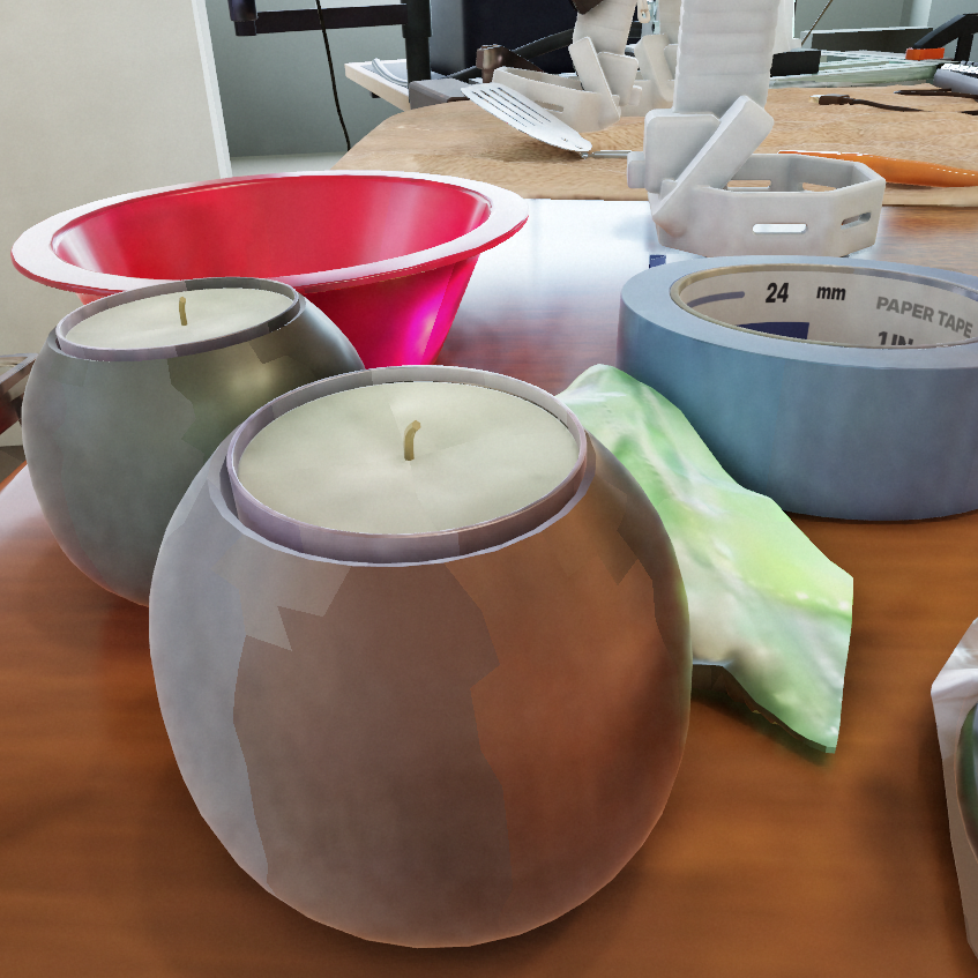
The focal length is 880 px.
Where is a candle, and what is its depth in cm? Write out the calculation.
Location: (240, 299)
Edge pixels: (57, 338), (299, 298)
Size in pixels = √((299 − 57)² + (338 − 298)²) = 245 px
Real size ≈ 4.4 cm
Depth = focal length × real size / size in pixels = 880 × 4.4 / 245 = 15.8 cm
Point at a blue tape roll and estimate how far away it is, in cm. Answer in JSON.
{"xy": [941, 407], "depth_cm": 17.8}
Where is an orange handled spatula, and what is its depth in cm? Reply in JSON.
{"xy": [542, 129], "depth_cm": 54.9}
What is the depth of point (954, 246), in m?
0.373
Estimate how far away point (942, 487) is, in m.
0.186
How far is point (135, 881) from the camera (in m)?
0.119
